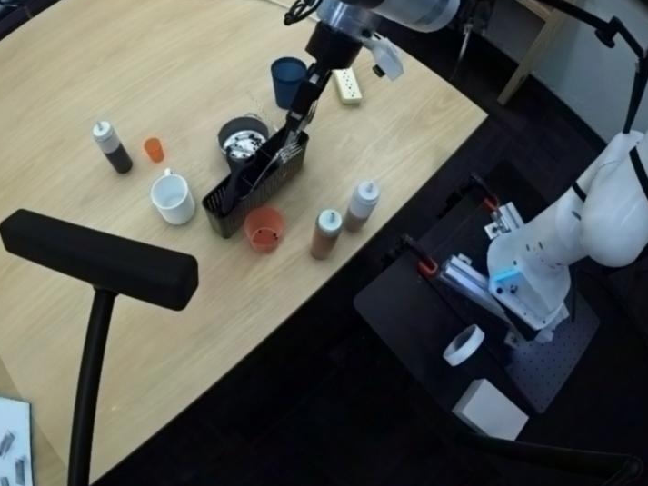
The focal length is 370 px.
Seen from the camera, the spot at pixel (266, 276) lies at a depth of 74.4cm.
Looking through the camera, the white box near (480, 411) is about 64.5cm away.
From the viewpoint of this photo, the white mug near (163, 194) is 73.7cm away.
